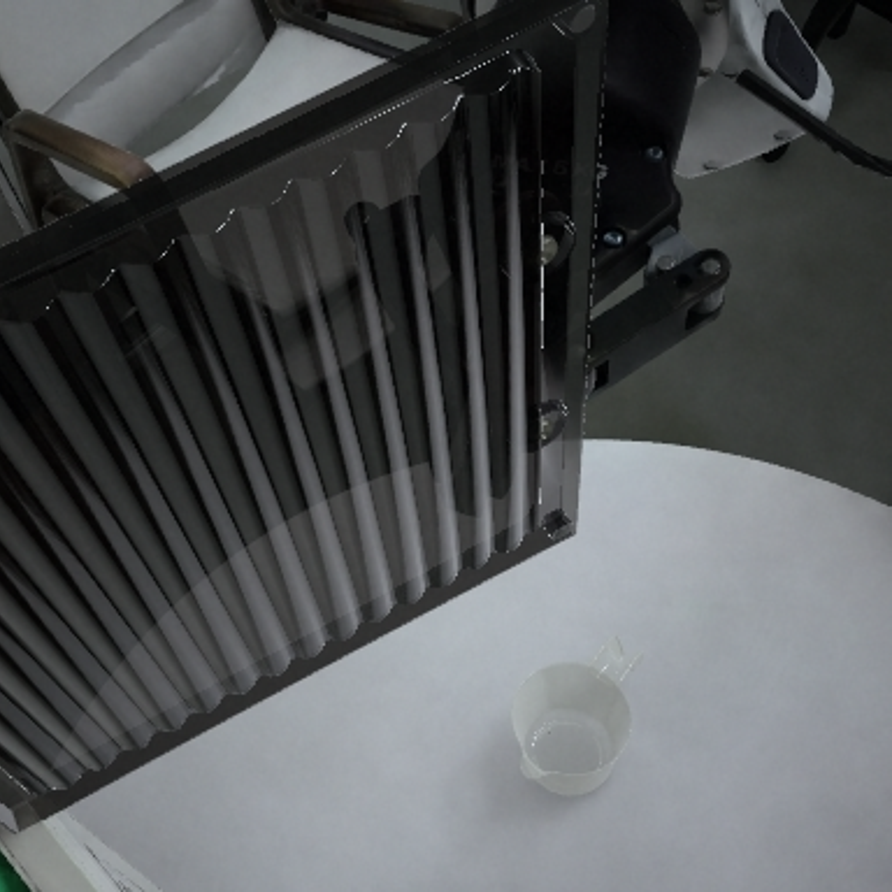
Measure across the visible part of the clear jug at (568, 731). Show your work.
Actual span ≈ 9.8 cm
Edges: (559, 794), (580, 662)
Apparent span = √((580 - 559)² + (794 - 662)²) = 134 px
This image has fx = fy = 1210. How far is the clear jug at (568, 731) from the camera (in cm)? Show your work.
Depth = focal length · actual span / apparent span = 1210 · 9.8 / 134 = 88.5 cm
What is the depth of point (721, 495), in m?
1.004
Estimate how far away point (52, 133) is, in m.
1.344
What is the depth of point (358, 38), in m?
1.629
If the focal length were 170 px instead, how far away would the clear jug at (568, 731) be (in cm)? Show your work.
Depth = focal length · actual span / apparent span = 170 · 9.8 / 134 = 12.4 cm
